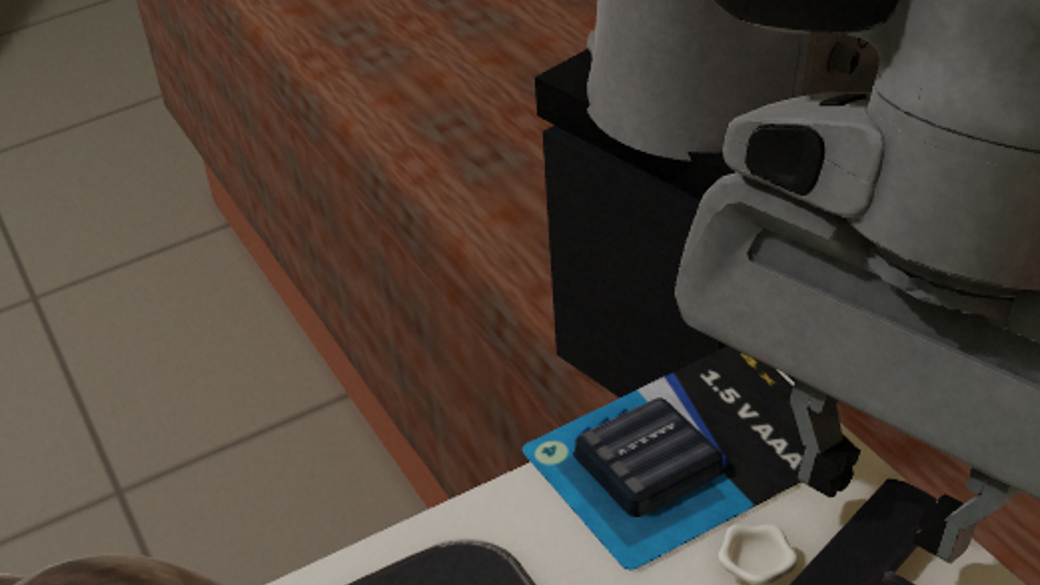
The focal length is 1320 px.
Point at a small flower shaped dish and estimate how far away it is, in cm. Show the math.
Location: (745, 554)
Opposite edges: (718, 555), (796, 555)
Size in pixels = 796 - 718 = 78 px
Physical size: about 3.0 cm
Depth = focal length * physical size / size in pixels = 1320 * 3.0 / 78 = 50.8 cm
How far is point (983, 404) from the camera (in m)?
0.453
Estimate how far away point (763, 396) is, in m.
0.595
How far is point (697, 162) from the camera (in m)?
0.708
